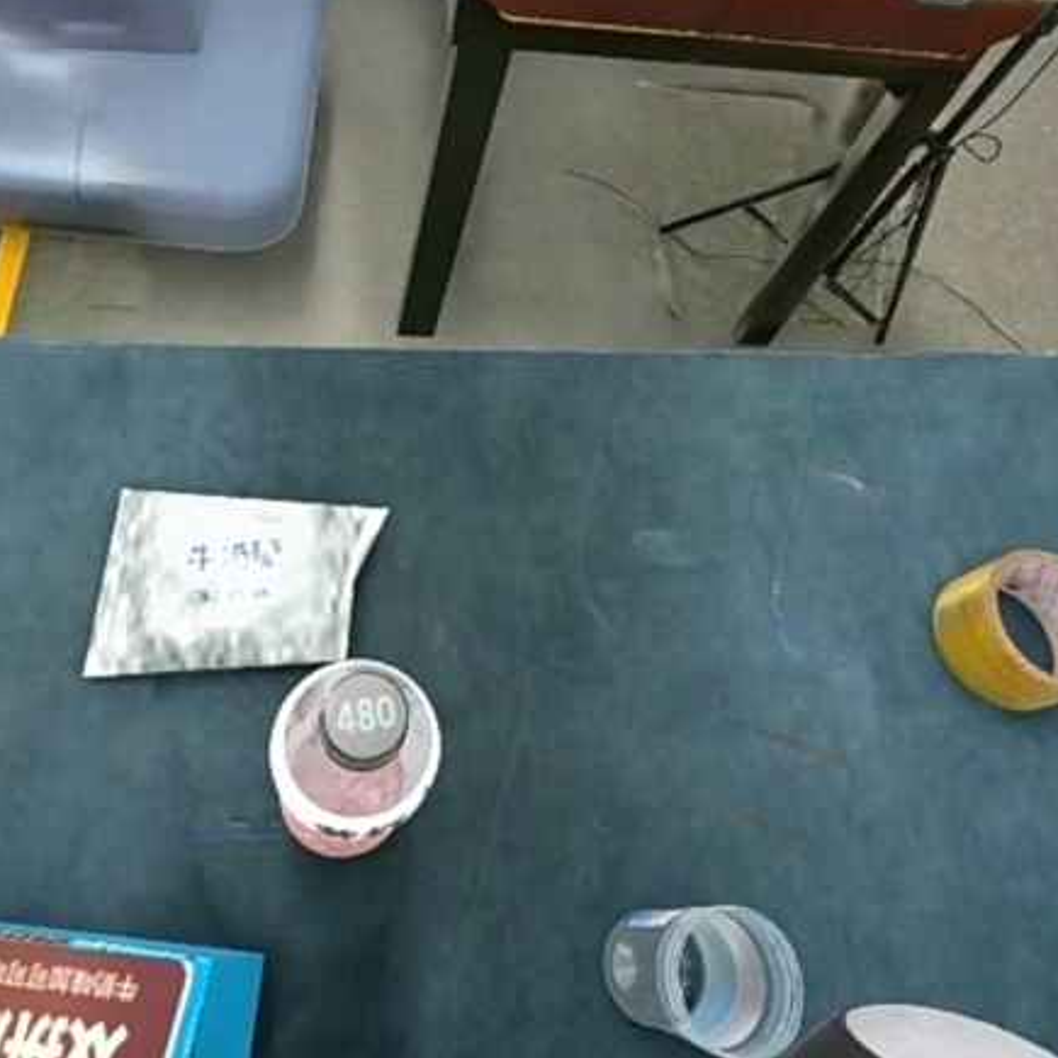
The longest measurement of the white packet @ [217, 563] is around 14.0cm.
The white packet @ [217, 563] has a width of 9.6cm.
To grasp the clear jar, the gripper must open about 5.8cm.
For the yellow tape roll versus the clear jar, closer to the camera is the clear jar.
